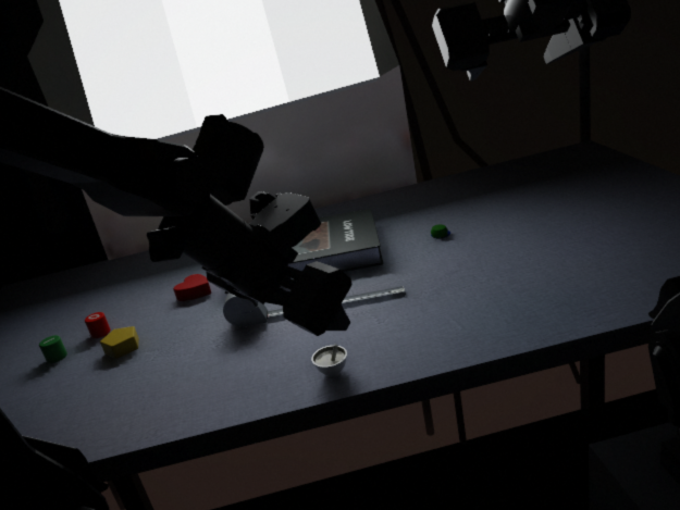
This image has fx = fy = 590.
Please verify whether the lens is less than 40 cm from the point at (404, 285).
No.
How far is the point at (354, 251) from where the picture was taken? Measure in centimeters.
Approx. 89.6 cm.
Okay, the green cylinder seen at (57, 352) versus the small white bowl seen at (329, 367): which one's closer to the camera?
The small white bowl.
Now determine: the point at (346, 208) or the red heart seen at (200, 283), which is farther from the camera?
The point at (346, 208).
